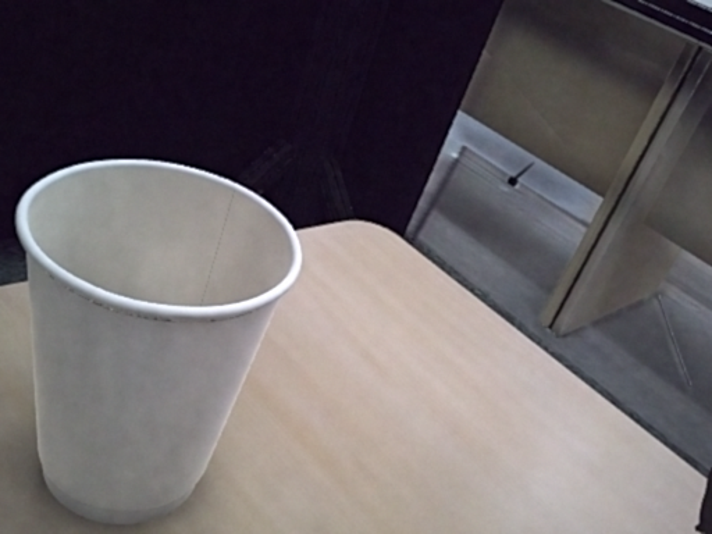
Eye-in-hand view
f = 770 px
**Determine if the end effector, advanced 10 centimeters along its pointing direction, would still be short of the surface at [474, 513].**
Yes.

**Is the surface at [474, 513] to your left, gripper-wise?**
No.

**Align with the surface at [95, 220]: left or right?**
Left.

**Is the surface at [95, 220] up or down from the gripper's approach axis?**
Down.

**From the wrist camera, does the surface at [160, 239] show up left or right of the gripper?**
Left.

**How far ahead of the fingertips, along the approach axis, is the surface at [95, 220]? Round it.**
About 18 centimeters.

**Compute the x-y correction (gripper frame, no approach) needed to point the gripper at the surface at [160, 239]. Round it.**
7 centimeters left; 6 centimeters down.

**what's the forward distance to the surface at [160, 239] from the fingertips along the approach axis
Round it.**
About 19 centimeters.

